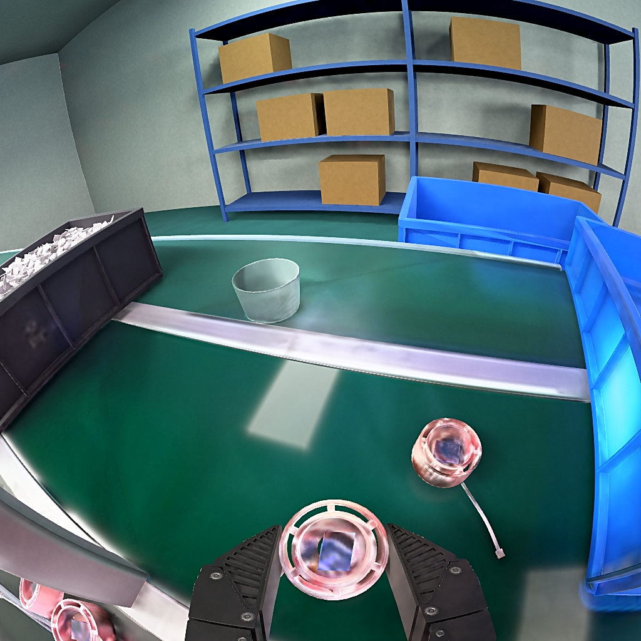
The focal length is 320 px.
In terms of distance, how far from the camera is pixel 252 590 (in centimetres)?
9.0

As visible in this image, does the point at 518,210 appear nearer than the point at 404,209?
No

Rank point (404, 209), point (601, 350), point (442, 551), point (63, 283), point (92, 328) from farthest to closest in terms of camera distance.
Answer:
point (404, 209) → point (92, 328) → point (63, 283) → point (601, 350) → point (442, 551)

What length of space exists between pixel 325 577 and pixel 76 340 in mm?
504

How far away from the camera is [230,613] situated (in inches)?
2.91

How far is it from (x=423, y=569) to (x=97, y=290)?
1.851 ft

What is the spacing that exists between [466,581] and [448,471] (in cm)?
13.5

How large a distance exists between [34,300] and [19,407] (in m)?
0.16

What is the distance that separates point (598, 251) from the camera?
30.5 cm

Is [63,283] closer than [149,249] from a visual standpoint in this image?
Yes

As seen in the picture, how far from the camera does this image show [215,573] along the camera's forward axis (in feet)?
0.32

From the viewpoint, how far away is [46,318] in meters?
0.35

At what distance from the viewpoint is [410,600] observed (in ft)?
0.28

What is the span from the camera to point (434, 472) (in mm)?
212

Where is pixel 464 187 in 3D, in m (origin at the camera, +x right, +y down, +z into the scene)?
(0.431, -0.399, 0.826)

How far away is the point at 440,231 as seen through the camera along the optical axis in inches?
22.54

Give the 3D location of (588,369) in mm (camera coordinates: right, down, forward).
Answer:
(322, 58, 282)
